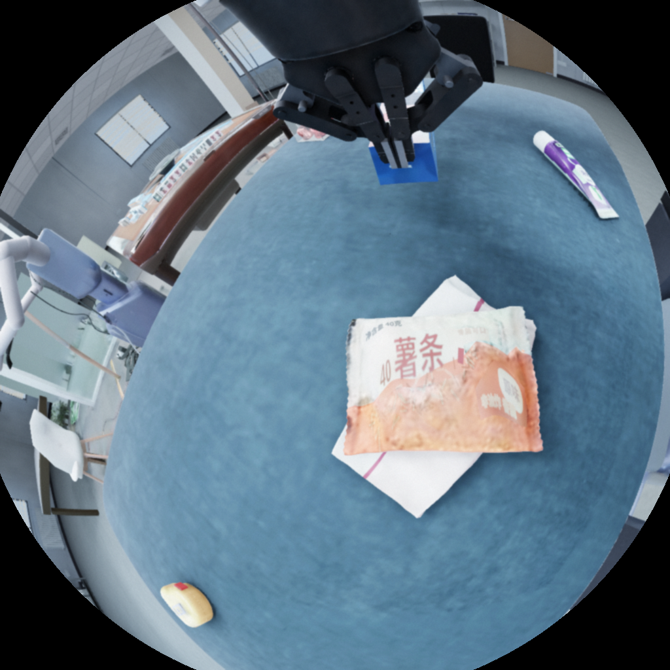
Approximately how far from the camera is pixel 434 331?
15.1 centimetres

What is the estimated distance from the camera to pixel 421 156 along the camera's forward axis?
167 millimetres

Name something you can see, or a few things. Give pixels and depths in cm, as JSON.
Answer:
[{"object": "purple toothpaste tube", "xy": [548, 152], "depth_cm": 19.2}]

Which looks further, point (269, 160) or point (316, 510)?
point (269, 160)

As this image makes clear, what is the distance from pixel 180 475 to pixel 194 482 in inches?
1.19

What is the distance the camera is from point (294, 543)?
174 mm

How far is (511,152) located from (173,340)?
0.596 metres

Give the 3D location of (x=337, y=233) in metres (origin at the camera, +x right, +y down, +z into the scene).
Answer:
(0.003, -0.120, 0.281)

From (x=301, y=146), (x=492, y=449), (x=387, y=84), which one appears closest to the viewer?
(x=387, y=84)

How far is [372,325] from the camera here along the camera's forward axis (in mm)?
177

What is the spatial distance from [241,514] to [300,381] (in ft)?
0.525

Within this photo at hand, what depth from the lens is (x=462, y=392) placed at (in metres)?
0.129

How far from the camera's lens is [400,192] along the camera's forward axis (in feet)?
0.894

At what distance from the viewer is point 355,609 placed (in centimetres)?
12.9

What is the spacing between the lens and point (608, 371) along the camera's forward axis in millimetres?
124

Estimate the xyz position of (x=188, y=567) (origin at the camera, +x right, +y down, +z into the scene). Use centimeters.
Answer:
(-19.9, 31.7, 19.1)

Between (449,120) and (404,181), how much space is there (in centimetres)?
30.4

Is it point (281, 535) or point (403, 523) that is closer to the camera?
point (403, 523)
